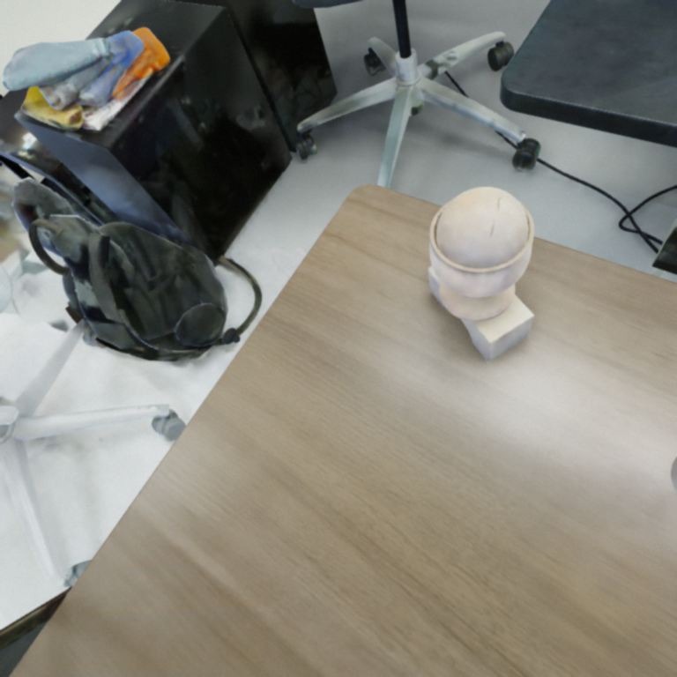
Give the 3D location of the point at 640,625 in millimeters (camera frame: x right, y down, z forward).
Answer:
(138, 132, 211)

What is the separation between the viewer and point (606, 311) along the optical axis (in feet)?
0.89

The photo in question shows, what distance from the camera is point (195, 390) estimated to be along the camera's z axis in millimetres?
1144

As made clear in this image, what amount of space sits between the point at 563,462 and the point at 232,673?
20.8cm

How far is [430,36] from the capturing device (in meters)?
1.46

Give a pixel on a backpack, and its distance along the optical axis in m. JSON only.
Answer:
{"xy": [138, 316], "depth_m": 1.113}

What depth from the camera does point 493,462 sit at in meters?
0.25

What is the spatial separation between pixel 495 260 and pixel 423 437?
11.4cm

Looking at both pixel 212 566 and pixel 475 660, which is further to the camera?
pixel 212 566

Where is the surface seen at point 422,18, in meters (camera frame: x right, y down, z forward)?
(0.275, -1.044, 1.500)

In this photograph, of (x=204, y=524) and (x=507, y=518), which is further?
(x=204, y=524)

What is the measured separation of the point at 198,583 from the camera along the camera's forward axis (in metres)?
0.27

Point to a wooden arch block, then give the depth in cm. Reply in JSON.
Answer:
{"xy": [495, 336], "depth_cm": 25.2}

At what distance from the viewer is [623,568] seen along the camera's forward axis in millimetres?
221

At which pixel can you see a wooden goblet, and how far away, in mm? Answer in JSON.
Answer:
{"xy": [481, 305], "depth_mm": 252}

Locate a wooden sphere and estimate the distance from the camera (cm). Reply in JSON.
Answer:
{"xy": [498, 222], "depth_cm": 19.6}

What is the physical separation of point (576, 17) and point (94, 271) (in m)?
0.85

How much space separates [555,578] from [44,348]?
1461mm

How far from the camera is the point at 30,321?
1.39 metres

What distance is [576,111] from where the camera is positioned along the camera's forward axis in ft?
1.02

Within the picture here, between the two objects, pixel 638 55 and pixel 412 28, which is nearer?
pixel 638 55
